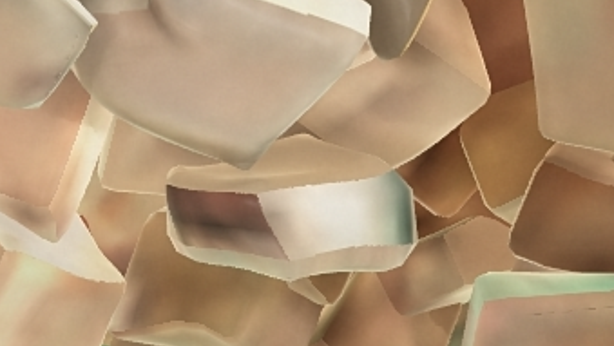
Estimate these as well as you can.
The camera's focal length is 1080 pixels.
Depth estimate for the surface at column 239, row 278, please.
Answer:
13.9 cm.
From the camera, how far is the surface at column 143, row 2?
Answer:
The surface at column 143, row 2 sits about 9.4 cm away.
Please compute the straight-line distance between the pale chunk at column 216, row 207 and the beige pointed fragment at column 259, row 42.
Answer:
Straight line: 2.3 cm.
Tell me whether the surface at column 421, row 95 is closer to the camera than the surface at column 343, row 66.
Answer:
no
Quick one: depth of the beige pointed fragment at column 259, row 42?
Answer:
Somewhere near 9.2 cm.
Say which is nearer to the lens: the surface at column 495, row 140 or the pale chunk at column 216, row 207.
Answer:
The pale chunk at column 216, row 207 is in front.
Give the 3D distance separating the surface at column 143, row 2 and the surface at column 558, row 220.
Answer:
Close to 4.9 cm.
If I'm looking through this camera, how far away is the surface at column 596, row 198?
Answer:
11.0 cm.
